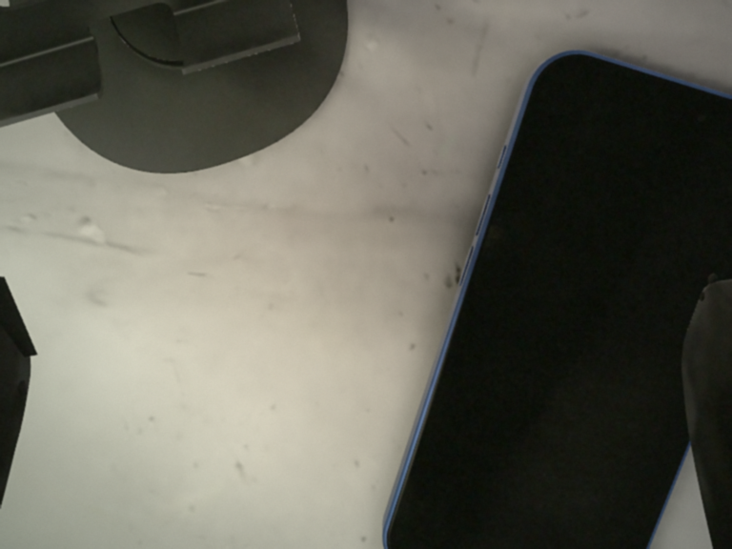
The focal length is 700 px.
Input: How much does the wrist need to advance for the fingertips to be even with pixel 94,433, in centimeters? Format: JSON
Output: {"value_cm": 5.1}
Input: Compared with the jaws, is pixel 651,458 on the left or the right? Format: JSON
Output: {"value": "right"}
Input: distance from fingertips to pixel 91,389, in centimeters? Format: JSON
Output: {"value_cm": 13.0}
Input: My fingers vs pixel 94,433: how far apart, left to right, in centimeters? Format: JSON Count right as positive.
Output: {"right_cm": -7.5}
Input: Forward gap along the approach axis between gripper tips and pixel 651,458, in centimeters? Format: JSON
Output: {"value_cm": 4.1}
